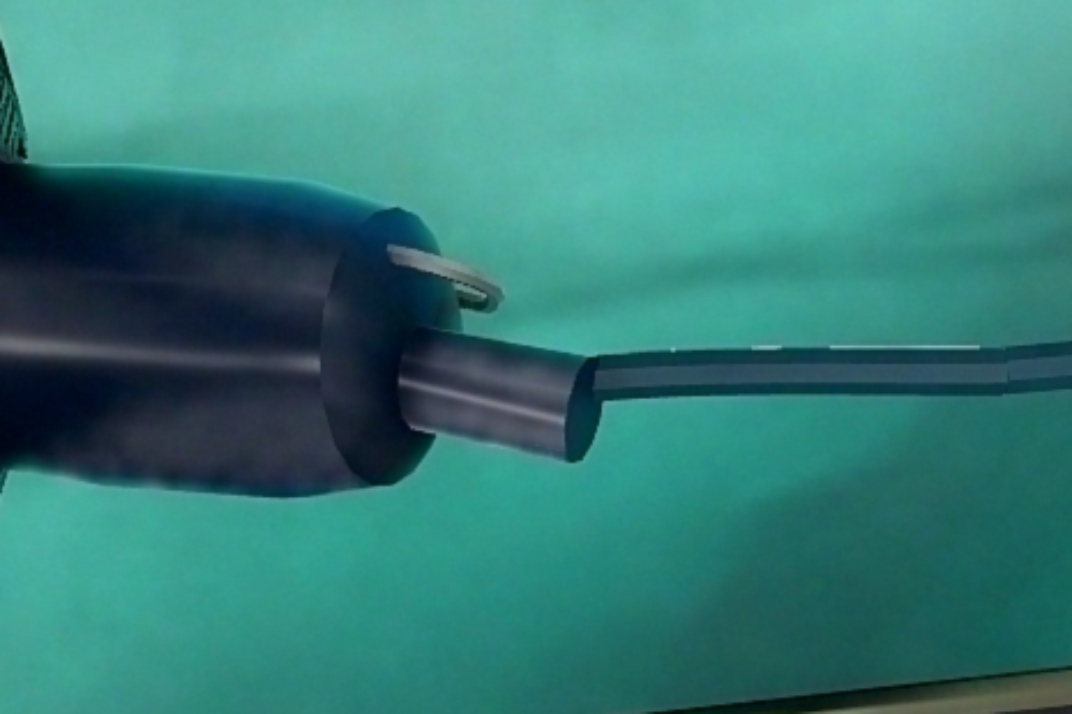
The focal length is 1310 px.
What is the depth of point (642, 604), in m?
0.259
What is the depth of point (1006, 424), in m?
0.245
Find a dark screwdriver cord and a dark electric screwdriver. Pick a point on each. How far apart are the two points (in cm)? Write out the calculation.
Dark screwdriver cord: pixel (937, 367), depth ≈ 14.0 cm
Dark electric screwdriver: pixel (328, 316), depth ≈ 13.7 cm
Offset across the image ≈ 6.5 cm
Depth offset = 14.0 - 13.7 = 0.3 cm
Total distance = sqrt(offset across the image^2 + depth offset^2) = sqrt(6.5^2 + 0.3^2) = 6.5 cm
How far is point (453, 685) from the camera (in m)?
0.266
